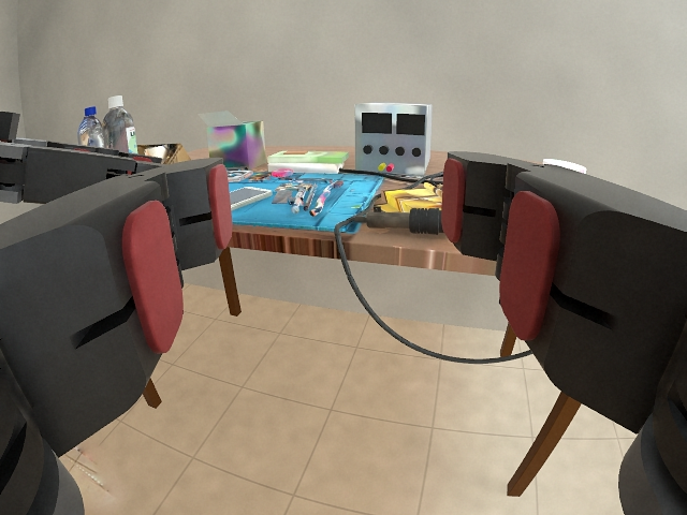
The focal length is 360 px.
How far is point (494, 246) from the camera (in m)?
0.13
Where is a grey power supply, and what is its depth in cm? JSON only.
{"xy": [398, 143], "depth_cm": 72.8}
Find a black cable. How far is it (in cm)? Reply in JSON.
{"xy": [510, 358], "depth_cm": 41.8}
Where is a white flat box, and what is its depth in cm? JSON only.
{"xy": [323, 167], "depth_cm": 75.6}
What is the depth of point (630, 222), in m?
0.05
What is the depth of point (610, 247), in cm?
5.2
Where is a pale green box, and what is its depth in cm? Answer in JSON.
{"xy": [305, 158], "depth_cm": 76.2}
